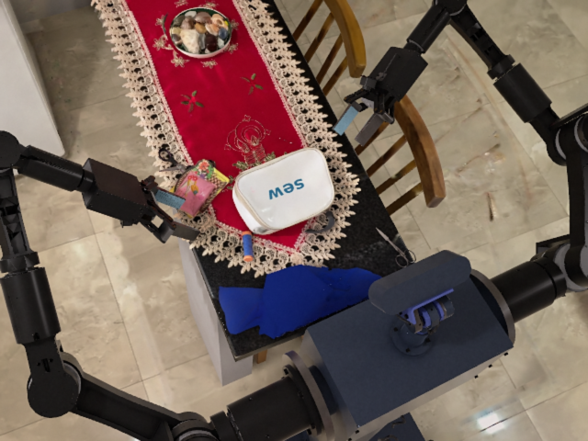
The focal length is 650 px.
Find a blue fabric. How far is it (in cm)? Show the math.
Location: (310, 302)
Edges: (225, 318), (378, 275)
Size in pixels = sqrt((378 - 225)^2 + (318 - 275)^2) = 159 px
Real size ≈ 31.0 cm
Depth = focal length * real size / size in pixels = 650 * 31.0 / 159 = 126.7 cm
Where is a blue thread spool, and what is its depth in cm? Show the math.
Location: (247, 244)
Edges: (246, 231), (248, 261)
Size in pixels = sqrt((248 - 246)^2 + (261 - 231)^2) = 30 px
Real size ≈ 6.1 cm
Depth = focal length * real size / size in pixels = 650 * 6.1 / 30 = 132.2 cm
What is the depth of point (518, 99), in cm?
129.9
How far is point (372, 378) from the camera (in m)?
1.054
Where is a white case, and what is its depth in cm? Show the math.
Location: (270, 192)
Edges: (237, 209), (329, 174)
Size in pixels = sqrt((329 - 237)^2 + (209 - 174)^2) = 98 px
Real size ≈ 19.9 cm
Depth = focal length * real size / size in pixels = 650 * 19.9 / 98 = 132.0 cm
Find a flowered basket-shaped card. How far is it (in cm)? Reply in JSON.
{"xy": [208, 171], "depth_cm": 136.1}
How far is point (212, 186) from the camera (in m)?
1.339
